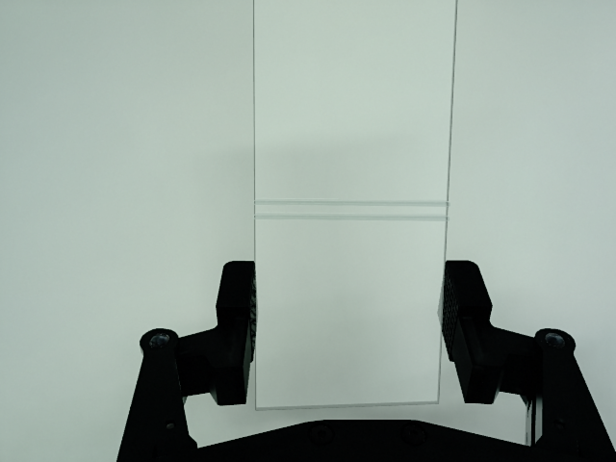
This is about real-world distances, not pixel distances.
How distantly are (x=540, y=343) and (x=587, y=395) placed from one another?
15 mm

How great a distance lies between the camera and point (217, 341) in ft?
0.438

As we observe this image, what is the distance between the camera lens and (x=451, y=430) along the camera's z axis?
106mm

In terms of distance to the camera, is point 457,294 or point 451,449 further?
point 457,294

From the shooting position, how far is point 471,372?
0.129 m

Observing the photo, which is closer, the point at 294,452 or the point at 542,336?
the point at 294,452

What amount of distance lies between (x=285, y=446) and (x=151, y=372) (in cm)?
3.4

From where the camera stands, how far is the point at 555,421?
112mm

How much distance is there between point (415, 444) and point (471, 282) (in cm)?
5.3

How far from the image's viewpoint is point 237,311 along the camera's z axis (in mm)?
139

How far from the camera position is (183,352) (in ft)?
0.428

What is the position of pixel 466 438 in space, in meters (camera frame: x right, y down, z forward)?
(0.027, 0.036, 0.105)

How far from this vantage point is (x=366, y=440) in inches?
4.11

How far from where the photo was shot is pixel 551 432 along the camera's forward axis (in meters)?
0.110

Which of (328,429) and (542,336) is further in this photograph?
(542,336)

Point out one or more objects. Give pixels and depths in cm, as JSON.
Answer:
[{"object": "long clear divider", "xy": [348, 288], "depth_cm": 15.5}]

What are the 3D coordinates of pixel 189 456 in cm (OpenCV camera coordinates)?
(-2.0, 3.8, 10.2)

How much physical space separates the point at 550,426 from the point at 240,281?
7.4 centimetres
